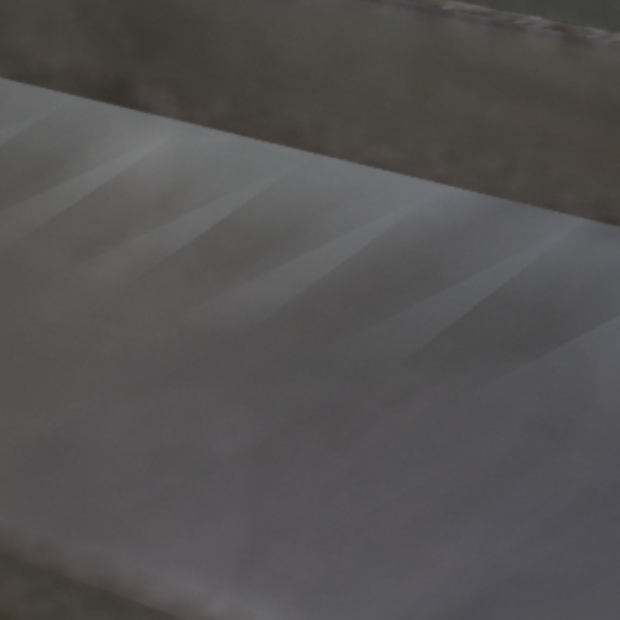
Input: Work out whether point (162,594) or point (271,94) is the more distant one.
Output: Point (271,94).
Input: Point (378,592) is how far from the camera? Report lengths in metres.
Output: 0.357 m.
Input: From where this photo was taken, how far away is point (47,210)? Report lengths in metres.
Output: 0.447 m.
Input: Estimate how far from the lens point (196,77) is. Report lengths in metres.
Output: 0.461 m.
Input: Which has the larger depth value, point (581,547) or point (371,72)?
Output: Point (371,72).
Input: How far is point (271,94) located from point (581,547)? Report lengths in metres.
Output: 0.109 m.
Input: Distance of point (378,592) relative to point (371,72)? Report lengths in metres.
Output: 0.097 m.
